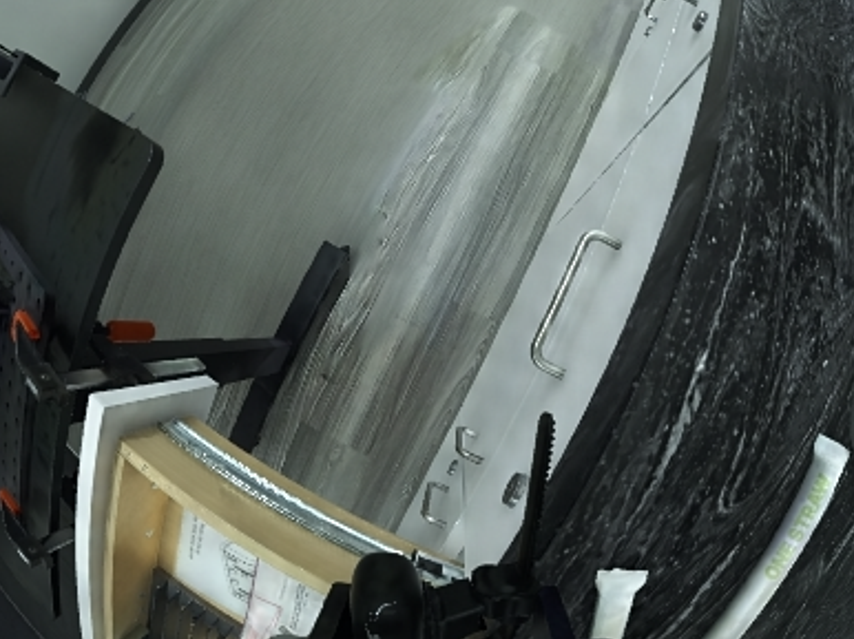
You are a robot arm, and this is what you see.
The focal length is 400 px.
Operator: Which is nearer to the fingertips of the gripper, the white wrapped straw seen at (835,458) or the open drawer seen at (160,430)? Use a full sentence.
Robot: In the comparison of the white wrapped straw seen at (835,458) and the open drawer seen at (160,430), the gripper's nearest is the white wrapped straw.
